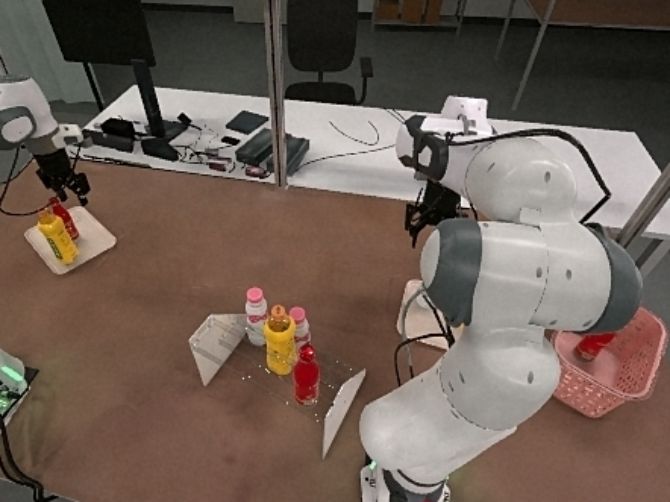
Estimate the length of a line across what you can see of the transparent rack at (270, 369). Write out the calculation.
Physical span ≈ 39.0 cm
Opposite edges: (189, 338), (345, 414)
Apparent span = √((345 - 189)² + (414 - 338)²) = 174 px
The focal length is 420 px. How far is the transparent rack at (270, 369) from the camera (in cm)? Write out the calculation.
Depth = focal length × physical span / apparent span = 420 × 39.0 / 174 = 94.1 cm
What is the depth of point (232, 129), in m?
2.040
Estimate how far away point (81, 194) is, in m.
1.136
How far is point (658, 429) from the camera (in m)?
0.986
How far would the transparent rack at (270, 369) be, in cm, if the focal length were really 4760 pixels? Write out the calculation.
Depth = focal length × physical span / apparent span = 4760 × 39.0 / 174 = 1066.9 cm
